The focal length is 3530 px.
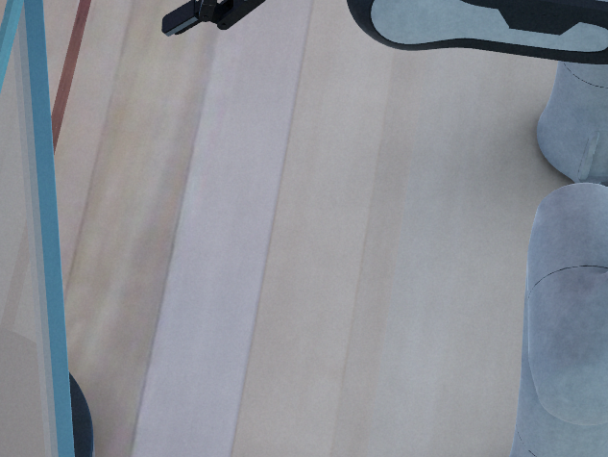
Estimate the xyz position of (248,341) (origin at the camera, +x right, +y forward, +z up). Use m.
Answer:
(-0.059, 3.729, -0.119)

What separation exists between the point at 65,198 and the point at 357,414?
0.43 m

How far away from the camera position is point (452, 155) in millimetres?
3895

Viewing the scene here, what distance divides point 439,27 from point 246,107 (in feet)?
3.14

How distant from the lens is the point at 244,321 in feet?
12.29

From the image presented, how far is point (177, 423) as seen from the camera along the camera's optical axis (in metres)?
3.66

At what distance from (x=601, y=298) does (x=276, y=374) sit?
55.3 centimetres

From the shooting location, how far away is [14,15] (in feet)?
8.41

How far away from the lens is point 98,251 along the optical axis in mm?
3804

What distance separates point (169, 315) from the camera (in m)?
3.75

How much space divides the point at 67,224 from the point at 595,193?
71.0 centimetres

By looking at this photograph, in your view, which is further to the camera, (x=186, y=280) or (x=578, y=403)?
(x=186, y=280)

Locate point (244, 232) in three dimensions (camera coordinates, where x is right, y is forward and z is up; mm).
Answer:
(-64, 3823, -4)

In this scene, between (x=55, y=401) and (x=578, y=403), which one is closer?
(x=55, y=401)

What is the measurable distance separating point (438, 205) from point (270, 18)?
0.33 metres

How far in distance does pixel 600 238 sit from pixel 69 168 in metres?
0.78

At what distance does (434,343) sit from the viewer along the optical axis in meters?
3.73

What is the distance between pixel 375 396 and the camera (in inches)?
145.07

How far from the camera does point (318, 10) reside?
4.03m

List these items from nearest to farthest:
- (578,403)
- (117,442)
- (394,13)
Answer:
(394,13), (578,403), (117,442)

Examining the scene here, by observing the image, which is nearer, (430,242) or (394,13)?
(394,13)

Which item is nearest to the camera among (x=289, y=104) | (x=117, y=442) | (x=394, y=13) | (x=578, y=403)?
(x=394, y=13)

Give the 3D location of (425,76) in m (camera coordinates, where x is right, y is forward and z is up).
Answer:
(0.136, 3.968, 0.170)
